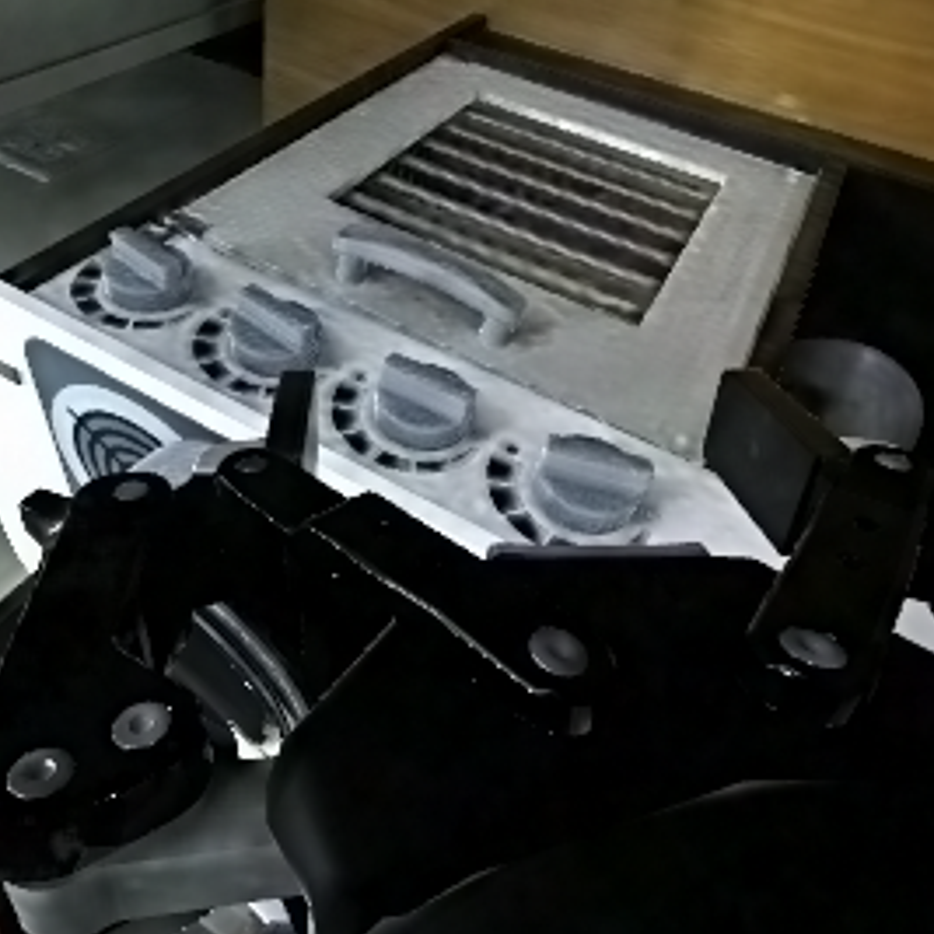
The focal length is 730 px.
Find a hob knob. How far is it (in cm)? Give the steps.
Position in the image: (585, 491)
Edges: (535, 464), (636, 504)
Size in pixels = sqrt((636 - 535)^2 + (504 - 464)^2) = 109 px
True size ≈ 3.8 cm
Distance = focal length * true size / size in pixels = 730 * 3.8 / 109 = 25.4 cm
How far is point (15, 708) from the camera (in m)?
0.072
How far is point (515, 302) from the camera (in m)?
0.324
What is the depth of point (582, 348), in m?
0.348
